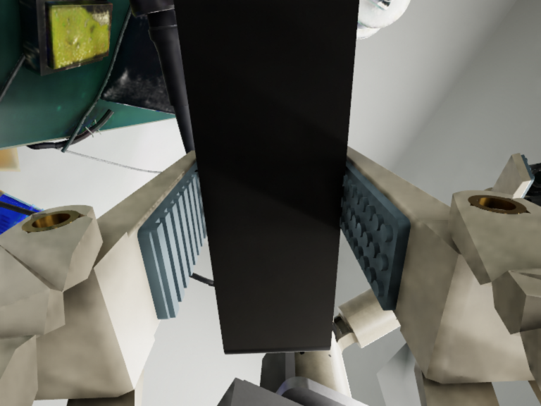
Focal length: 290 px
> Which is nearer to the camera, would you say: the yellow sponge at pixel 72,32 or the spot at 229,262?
spot at 229,262
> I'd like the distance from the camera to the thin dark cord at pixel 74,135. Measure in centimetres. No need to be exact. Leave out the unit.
29
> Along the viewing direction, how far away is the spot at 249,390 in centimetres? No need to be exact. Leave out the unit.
31
